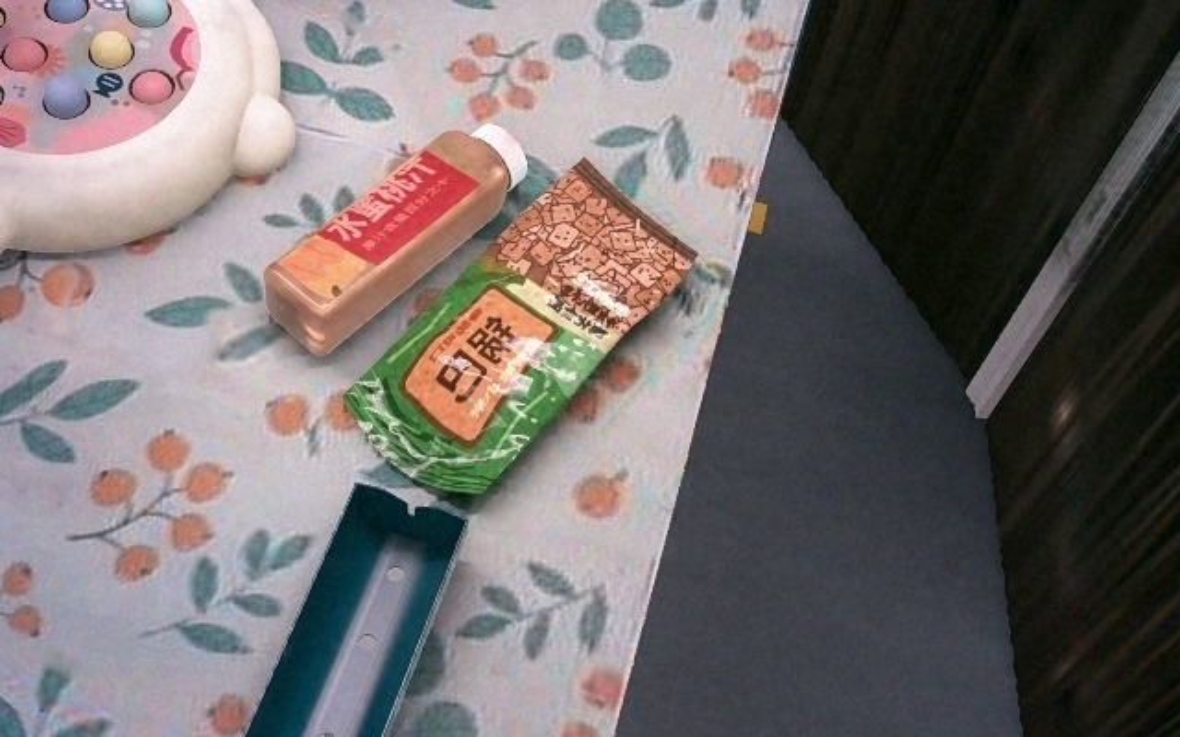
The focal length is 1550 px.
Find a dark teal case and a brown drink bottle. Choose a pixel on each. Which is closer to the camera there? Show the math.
Dark teal case: at (336, 603), depth ≈ 74.0 cm
Brown drink bottle: at (404, 207), depth ≈ 81.9 cm
Compare the depths: 74.0 < 81.9
Closer: dark teal case
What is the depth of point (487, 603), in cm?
75.8
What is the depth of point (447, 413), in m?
0.788
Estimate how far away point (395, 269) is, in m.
0.807
